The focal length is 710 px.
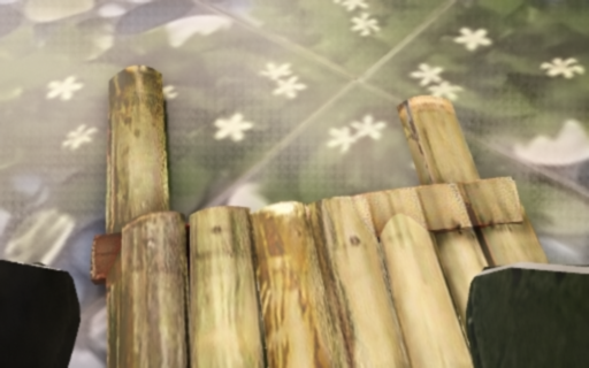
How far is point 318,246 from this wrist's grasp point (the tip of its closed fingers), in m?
0.212

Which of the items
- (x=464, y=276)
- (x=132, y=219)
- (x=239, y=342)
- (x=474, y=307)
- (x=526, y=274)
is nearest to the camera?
(x=526, y=274)

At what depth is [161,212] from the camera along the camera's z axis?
1.111 ft

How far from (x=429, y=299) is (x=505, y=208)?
61 mm

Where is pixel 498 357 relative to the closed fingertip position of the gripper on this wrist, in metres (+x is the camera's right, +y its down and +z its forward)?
(0.033, 0.012, -0.013)

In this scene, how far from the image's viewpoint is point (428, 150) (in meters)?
0.381

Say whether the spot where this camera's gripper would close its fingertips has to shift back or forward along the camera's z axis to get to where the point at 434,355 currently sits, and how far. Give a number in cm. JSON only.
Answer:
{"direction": "forward", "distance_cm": 17.0}

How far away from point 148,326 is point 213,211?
0.210ft

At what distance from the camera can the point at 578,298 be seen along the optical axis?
0.070m

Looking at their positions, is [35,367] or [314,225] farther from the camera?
[314,225]

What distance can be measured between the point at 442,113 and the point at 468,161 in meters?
0.036

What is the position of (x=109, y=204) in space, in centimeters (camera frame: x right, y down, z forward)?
(-9.5, 1.0, 36.5)

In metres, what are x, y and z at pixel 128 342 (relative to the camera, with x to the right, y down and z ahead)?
(-0.070, 0.067, 0.299)

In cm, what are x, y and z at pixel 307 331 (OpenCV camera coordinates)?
(0.5, 6.1, 28.9)

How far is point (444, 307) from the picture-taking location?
297 mm

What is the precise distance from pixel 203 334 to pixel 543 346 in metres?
0.227

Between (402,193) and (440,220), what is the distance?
2.2 centimetres

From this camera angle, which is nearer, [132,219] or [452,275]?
[452,275]

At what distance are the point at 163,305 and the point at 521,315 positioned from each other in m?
0.237

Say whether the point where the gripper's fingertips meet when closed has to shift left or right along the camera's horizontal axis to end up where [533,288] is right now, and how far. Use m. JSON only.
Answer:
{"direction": "right", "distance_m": 0.033}

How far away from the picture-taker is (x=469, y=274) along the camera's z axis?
312 mm

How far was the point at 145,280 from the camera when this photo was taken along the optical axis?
0.315 m

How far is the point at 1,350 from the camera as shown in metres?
0.088

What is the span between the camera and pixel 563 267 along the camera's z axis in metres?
0.076

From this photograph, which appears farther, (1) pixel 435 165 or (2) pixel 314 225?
(1) pixel 435 165

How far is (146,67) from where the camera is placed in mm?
432

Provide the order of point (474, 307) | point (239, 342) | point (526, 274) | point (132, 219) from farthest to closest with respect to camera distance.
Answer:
point (132, 219)
point (239, 342)
point (474, 307)
point (526, 274)
